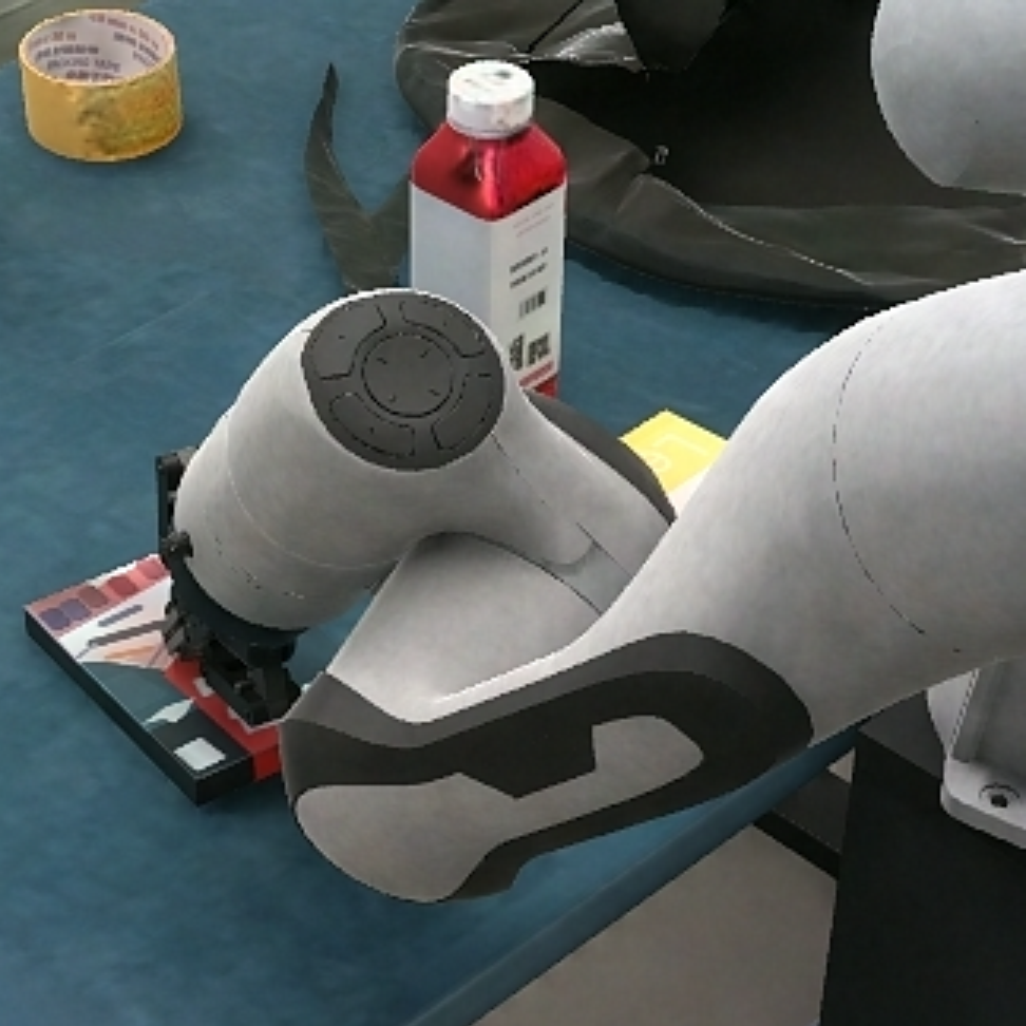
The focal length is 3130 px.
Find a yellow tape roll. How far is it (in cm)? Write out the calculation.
Position in the image: (71, 64)
Edges: (25, 92), (176, 77)
Apparent size = √((176 − 25)² + (92 − 77)²) = 152 px
Actual size ≈ 8.5 cm
Depth = focal length × actual size ÷ apparent size = 3130 × 8.5 ÷ 152 = 175.0 cm
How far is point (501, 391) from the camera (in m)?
1.086
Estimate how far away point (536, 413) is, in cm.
111.0
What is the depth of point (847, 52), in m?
1.829
